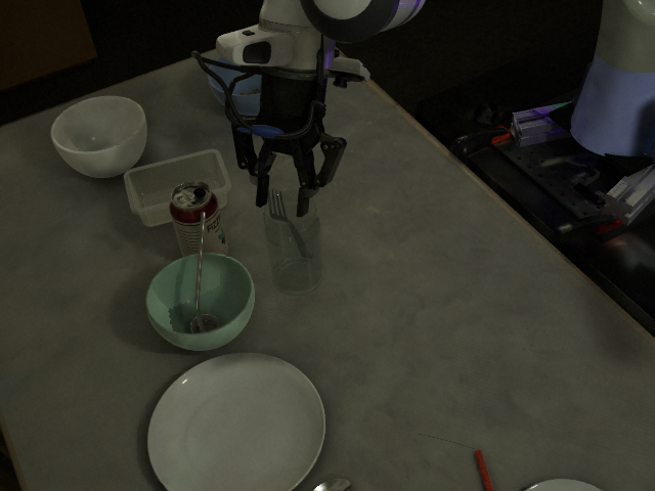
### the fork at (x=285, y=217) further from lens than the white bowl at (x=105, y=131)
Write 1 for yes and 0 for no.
0

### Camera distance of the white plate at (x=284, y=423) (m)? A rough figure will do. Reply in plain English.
The camera's distance to the white plate at (x=284, y=423) comes out to 0.94m.

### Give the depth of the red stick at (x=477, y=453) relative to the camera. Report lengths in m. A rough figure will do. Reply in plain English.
The z-distance from the camera to the red stick at (x=477, y=453) is 0.90m.

